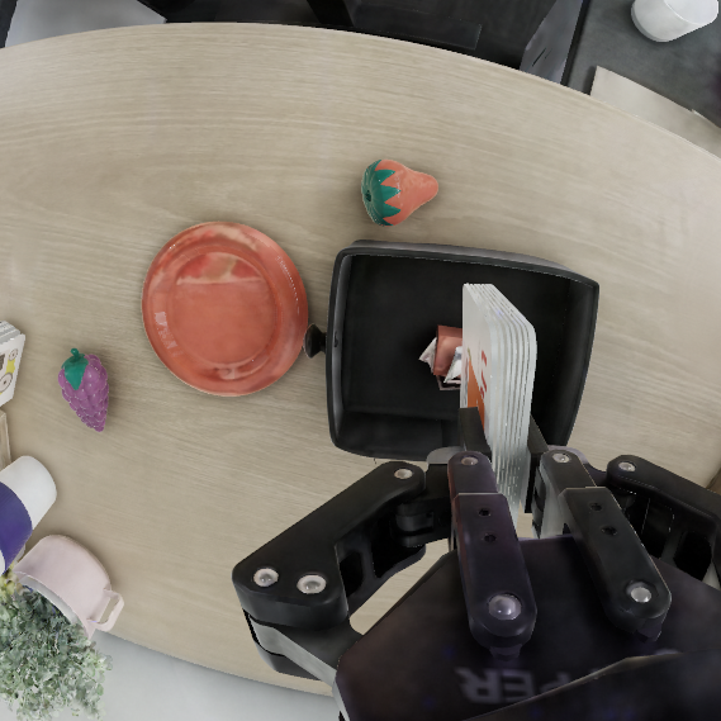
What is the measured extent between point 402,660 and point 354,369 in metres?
0.29

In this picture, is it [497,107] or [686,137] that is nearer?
[497,107]

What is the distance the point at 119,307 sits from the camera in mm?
370

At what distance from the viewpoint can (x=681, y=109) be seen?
388 millimetres

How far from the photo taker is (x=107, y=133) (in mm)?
323

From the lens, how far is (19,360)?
0.40 metres

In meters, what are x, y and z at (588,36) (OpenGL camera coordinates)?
(0.228, 0.371, -0.383)

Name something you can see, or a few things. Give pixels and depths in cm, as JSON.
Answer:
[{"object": "red-orange plate", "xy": [218, 304], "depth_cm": 35.6}, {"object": "pink mug", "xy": [57, 574], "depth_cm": 41.1}, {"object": "white mug", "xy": [653, 14], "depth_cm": 32.1}, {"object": "strawberry", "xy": [387, 189], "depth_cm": 27.4}, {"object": "white book", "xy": [497, 347], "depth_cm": 12.4}]

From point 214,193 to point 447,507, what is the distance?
304 millimetres

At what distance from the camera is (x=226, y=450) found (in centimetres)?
40.2

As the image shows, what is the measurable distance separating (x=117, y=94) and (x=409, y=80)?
0.786 ft

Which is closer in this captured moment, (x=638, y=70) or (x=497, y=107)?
(x=497, y=107)

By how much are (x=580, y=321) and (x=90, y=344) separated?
41.2 cm

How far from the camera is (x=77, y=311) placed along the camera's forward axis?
37.6 cm

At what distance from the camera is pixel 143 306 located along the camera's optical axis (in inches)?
14.02

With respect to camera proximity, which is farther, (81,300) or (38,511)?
(38,511)

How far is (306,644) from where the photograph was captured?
7.5 centimetres

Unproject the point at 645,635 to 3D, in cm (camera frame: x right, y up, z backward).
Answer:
(4.6, -4.5, -5.6)
